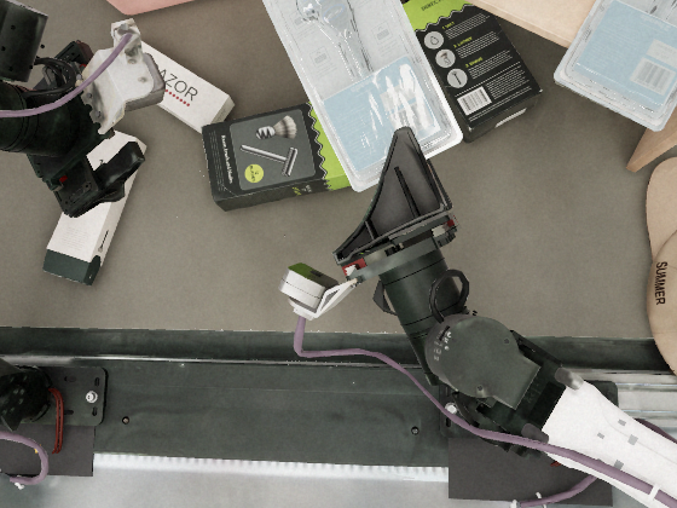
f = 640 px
(1) what is distance between pixel (653, 142) and the shaving razor @ (386, 90)
Solution: 35.8 cm or so.
(2) Estimate the camera's range to the shaving razor @ (386, 90).
Solution: Around 53.3 cm.
(3) Pixel (109, 126) or pixel (368, 324): which one is nearer the camera?
Solution: Pixel (109, 126) is in front.
